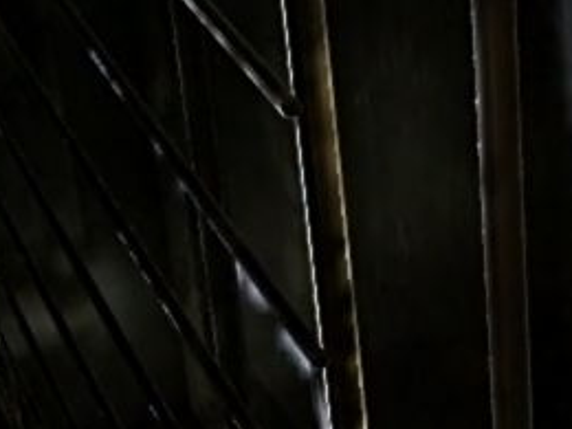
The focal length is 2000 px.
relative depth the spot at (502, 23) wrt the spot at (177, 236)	-0.228 metres
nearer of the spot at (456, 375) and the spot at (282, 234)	the spot at (456, 375)
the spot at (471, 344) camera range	0.363 metres
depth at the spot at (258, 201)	0.455 metres
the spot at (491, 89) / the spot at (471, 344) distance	0.088 metres
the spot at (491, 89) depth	0.286 metres
